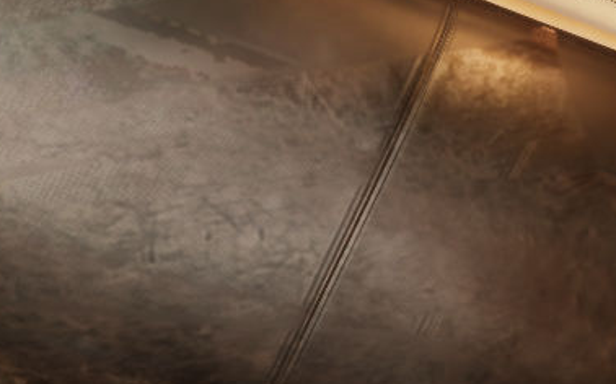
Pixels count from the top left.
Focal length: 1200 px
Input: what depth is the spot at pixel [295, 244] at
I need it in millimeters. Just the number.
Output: 950
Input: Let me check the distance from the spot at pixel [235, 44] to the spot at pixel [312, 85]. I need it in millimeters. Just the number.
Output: 66
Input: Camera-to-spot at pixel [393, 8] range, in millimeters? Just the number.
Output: 889
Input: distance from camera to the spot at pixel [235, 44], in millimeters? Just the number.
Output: 872
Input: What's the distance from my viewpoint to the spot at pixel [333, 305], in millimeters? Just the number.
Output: 983
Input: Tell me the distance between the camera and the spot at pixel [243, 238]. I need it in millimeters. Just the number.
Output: 939
